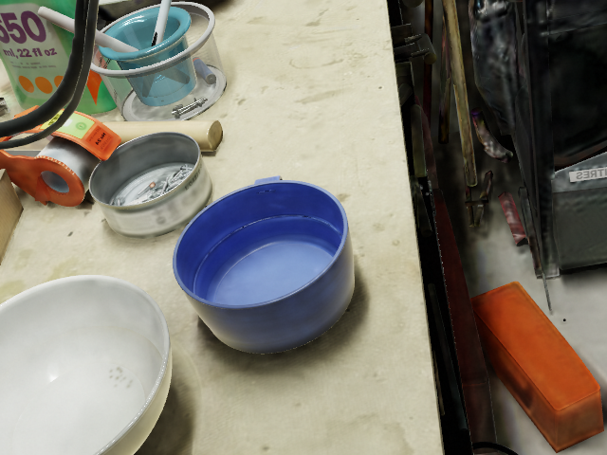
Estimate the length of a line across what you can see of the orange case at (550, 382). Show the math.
Real span ~ 32.8 cm
Edges: (482, 293), (591, 436)
Apparent span = sqrt((591 - 482)**2 + (436 - 293)**2) = 180 px
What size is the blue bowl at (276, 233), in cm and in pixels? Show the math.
Real span ~ 10.0 cm
Edges: (192, 306), (348, 227)
Apparent span = sqrt((348 - 192)**2 + (306 - 227)**2) = 175 px
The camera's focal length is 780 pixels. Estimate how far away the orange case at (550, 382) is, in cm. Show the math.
Distance from the camera = focal length * real span / apparent span = 780 * 32.8 / 180 = 142.1 cm
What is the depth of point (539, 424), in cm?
139.0
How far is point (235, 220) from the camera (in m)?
0.514
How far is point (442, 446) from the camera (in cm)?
39.7
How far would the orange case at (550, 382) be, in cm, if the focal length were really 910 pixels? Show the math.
Distance from the camera = focal length * real span / apparent span = 910 * 32.8 / 180 = 165.8 cm
